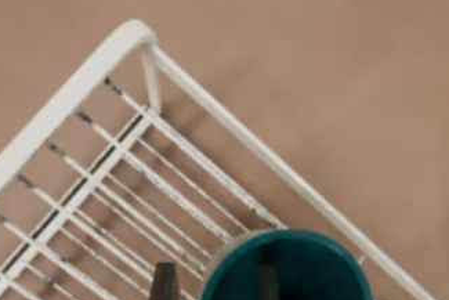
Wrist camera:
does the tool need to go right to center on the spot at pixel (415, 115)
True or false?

true

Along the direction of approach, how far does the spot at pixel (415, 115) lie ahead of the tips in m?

Depth-wise, along the approach, the spot at pixel (415, 115) lies in front of the fingers by 0.24 metres.

